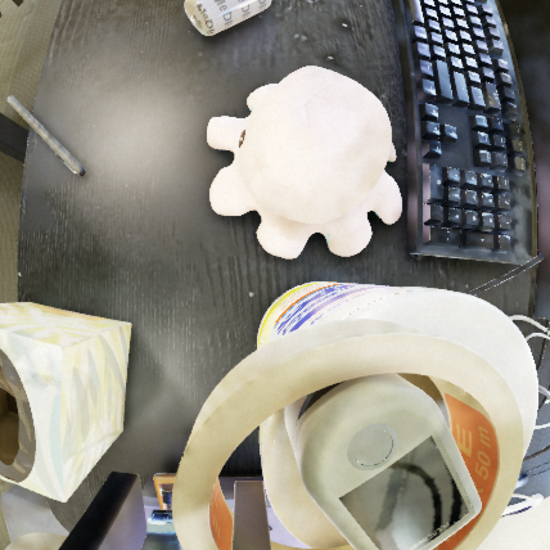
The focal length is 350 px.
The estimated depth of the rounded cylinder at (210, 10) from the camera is 260 millimetres.
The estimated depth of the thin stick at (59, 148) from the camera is 282 millimetres.
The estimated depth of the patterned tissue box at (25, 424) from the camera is 169 millimetres.
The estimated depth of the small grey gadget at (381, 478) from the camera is 64 millimetres.
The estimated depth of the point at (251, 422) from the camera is 70 millimetres.
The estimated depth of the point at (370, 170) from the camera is 224 millimetres.
